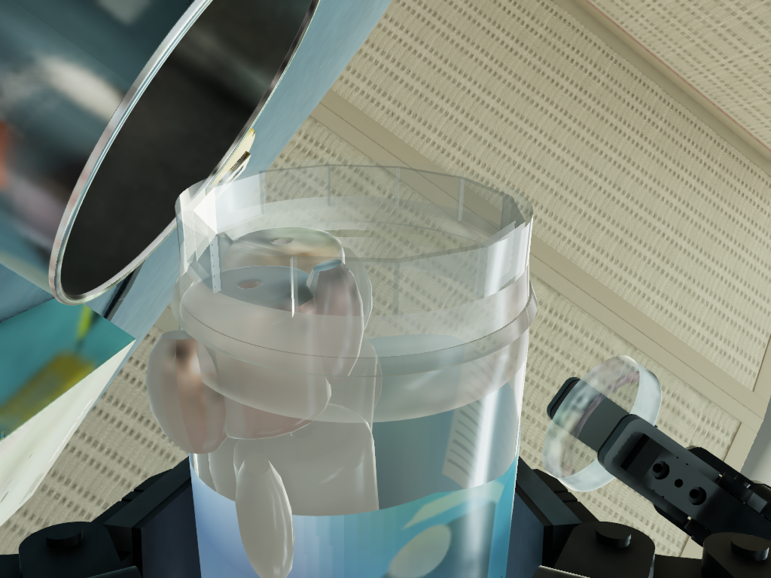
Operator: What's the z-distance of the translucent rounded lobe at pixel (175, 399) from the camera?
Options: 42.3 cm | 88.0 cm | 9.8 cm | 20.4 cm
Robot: 9.8 cm
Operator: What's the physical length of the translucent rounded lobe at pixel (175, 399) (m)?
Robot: 0.018 m
